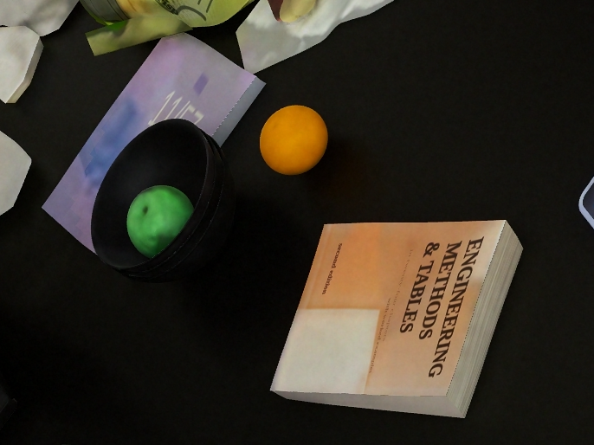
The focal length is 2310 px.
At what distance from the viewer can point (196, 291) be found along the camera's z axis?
2500mm

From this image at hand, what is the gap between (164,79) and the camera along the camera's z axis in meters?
2.711

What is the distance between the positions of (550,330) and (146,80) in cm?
79.5

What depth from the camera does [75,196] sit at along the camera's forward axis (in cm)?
272.0

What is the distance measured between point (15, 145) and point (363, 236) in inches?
27.93

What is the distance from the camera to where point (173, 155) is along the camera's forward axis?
2.548 metres

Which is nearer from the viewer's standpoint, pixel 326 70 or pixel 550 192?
pixel 550 192

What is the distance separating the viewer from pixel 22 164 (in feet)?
9.295

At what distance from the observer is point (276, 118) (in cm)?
244.0

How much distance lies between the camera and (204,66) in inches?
104.94

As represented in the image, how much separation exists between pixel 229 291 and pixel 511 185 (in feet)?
1.221

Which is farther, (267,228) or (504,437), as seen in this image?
(267,228)

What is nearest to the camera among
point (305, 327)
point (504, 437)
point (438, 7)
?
point (504, 437)

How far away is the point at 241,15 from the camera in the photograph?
2701 mm

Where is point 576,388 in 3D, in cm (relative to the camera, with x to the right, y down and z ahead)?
(24.8, 14.7, 205.4)

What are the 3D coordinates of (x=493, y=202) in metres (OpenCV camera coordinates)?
(0.191, -0.020, 2.247)

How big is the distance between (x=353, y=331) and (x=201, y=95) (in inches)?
19.73
